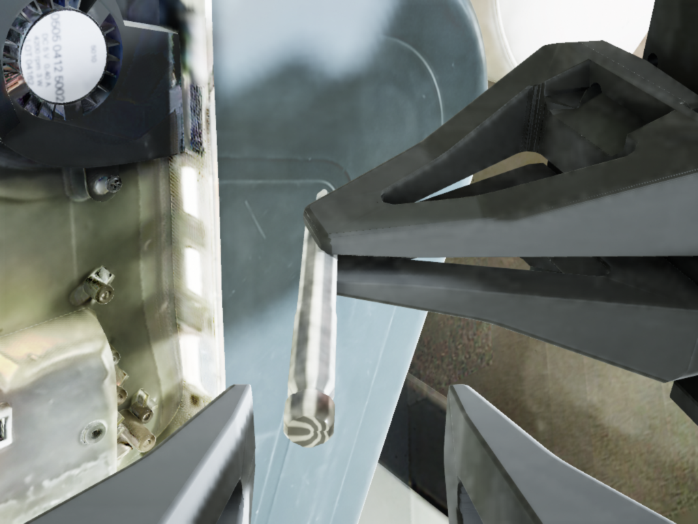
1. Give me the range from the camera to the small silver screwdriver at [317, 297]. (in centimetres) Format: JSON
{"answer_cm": 14.6}
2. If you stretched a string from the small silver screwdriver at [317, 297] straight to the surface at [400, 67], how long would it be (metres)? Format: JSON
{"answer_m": 0.161}
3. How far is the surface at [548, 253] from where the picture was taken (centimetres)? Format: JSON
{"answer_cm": 15.7}
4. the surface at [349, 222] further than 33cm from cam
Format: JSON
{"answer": false}
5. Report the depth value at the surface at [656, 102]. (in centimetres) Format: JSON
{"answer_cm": 16.6}
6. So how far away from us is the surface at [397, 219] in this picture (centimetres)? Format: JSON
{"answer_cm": 15.9}
